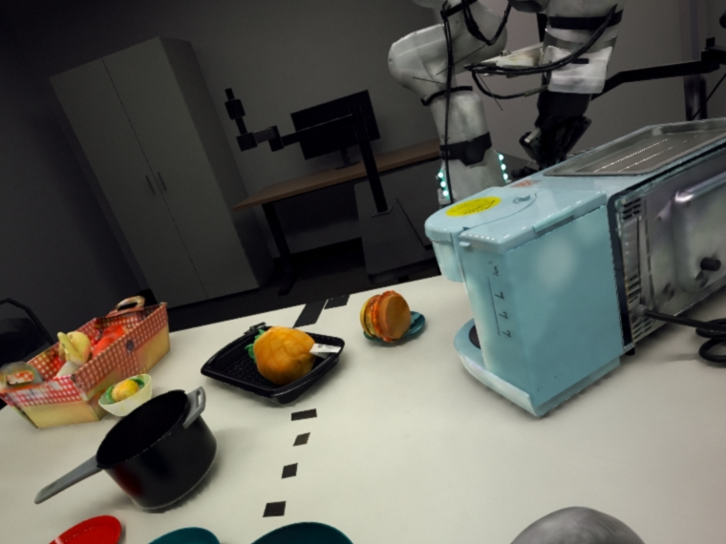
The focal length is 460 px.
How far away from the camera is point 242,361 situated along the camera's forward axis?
803 millimetres

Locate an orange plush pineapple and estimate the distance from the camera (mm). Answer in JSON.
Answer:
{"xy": [276, 358], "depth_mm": 649}

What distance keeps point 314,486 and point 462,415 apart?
181 millimetres

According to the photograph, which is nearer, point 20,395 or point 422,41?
point 20,395

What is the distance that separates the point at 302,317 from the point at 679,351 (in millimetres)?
626

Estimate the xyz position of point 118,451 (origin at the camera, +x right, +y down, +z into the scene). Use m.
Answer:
(-0.293, 0.216, 0.548)

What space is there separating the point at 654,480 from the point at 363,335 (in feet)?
1.522

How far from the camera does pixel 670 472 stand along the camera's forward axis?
15.07 inches

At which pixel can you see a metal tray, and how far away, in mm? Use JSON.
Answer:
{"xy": [688, 139], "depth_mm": 581}

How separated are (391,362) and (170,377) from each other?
430 millimetres

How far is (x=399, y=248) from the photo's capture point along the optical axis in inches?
42.28

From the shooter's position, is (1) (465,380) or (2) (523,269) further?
(1) (465,380)

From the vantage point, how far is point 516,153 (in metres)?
2.442

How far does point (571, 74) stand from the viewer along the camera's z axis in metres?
0.557

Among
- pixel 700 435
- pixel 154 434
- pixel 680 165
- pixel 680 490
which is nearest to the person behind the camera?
pixel 680 490

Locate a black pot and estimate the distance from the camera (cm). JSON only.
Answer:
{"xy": [171, 437], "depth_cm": 49.5}

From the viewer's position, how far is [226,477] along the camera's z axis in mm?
536

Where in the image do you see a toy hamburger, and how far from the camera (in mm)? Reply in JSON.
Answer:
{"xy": [375, 320], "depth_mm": 680}

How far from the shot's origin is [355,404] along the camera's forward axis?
597mm

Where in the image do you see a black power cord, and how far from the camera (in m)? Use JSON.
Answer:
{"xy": [721, 329], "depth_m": 0.466}

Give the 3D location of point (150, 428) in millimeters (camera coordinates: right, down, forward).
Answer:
(-271, 201, 583)

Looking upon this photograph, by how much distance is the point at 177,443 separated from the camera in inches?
19.67
